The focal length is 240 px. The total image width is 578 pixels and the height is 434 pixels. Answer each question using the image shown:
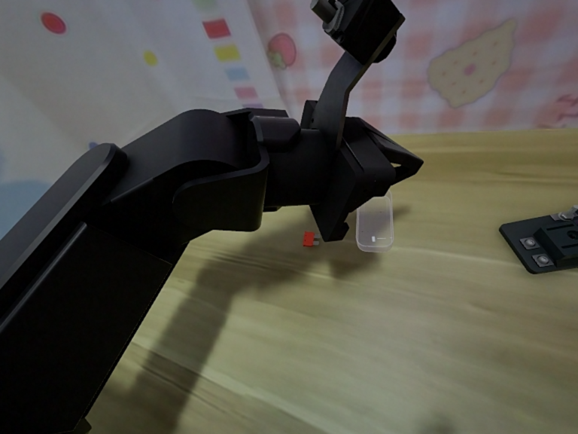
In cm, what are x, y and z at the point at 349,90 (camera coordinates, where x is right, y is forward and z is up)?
(3.4, 13.2, 7.0)

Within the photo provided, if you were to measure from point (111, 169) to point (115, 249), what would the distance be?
0.05 meters

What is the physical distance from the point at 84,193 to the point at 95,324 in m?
0.07

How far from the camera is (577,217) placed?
20.9 centimetres

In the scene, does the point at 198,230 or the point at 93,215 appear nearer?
the point at 93,215

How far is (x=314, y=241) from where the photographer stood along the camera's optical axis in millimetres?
277

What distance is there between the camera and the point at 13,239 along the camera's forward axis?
0.406 feet

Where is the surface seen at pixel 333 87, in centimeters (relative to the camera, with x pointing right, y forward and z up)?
(2.7, 14.3, 7.8)

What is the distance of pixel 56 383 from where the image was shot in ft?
0.40

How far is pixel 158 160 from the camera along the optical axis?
13.4cm

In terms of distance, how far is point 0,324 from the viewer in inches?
4.08

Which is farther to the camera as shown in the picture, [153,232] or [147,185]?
[153,232]

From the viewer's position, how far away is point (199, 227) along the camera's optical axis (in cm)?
15.1

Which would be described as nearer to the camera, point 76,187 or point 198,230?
point 76,187

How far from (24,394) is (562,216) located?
0.39 m

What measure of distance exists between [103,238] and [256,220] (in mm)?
86

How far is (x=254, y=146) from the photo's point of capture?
0.502ft

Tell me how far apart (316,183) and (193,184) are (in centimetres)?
7.8

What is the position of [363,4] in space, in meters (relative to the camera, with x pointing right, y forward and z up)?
(0.033, 0.104, 0.093)

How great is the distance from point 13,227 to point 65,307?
57 millimetres

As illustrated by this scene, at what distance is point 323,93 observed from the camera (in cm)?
15.7
